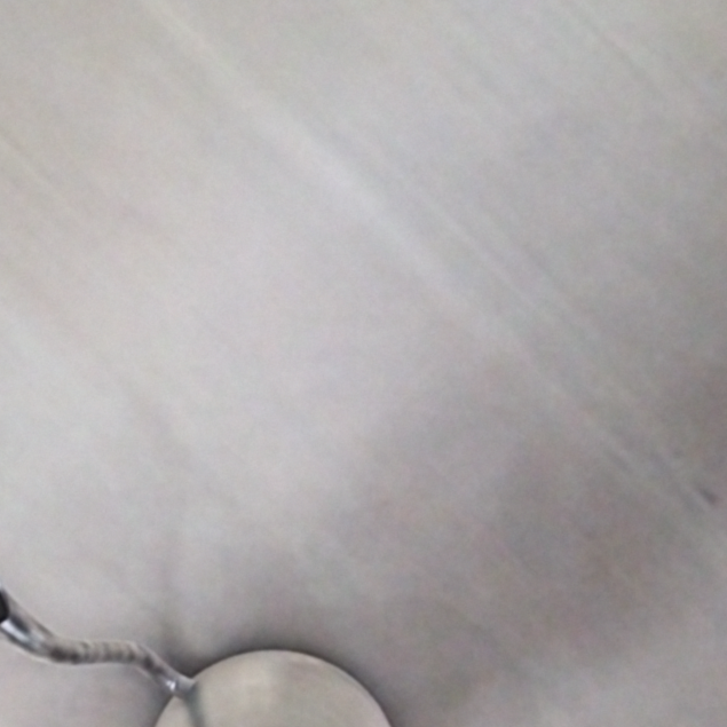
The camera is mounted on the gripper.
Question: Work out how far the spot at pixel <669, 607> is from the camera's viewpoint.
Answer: approx. 0.259 metres

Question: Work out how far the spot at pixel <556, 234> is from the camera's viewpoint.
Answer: approx. 0.264 metres

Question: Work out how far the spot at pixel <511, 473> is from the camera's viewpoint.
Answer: approx. 0.257 metres

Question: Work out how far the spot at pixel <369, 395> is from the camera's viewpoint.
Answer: approx. 0.254 metres

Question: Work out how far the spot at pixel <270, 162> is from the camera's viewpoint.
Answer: approx. 0.256 metres

